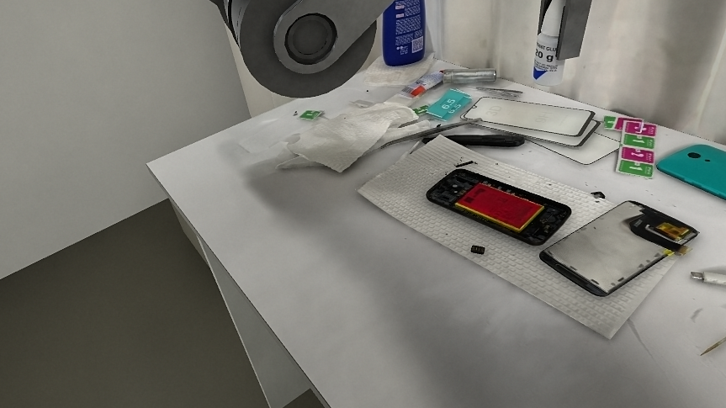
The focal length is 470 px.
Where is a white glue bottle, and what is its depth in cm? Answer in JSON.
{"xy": [547, 47], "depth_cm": 44.9}
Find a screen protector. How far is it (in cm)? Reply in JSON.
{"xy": [603, 145], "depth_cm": 57.7}
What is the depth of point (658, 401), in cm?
33.5
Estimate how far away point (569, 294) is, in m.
0.42
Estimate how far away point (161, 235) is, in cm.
185.7
